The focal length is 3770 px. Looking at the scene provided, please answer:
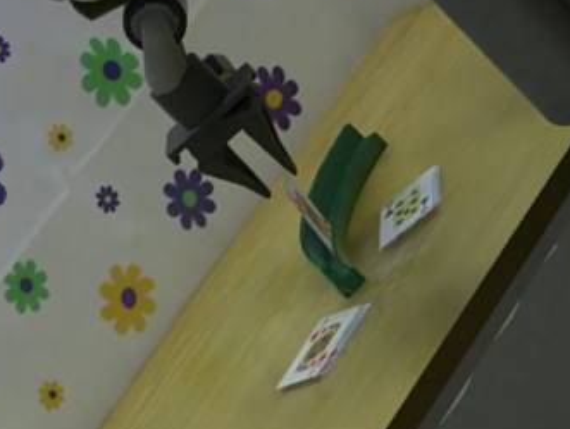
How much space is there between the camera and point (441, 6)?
9.899 ft

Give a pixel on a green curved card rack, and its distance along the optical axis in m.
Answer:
(346,174), 3.584 m

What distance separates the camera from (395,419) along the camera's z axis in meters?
3.102

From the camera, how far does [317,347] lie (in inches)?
131.36

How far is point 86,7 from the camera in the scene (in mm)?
3361

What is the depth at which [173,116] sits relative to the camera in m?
3.413

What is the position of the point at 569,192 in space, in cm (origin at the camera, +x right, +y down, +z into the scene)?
(24.5, -1.9, 325.1)

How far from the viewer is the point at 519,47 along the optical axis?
3.009 m

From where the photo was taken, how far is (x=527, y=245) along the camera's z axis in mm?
3214

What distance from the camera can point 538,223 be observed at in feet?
10.582
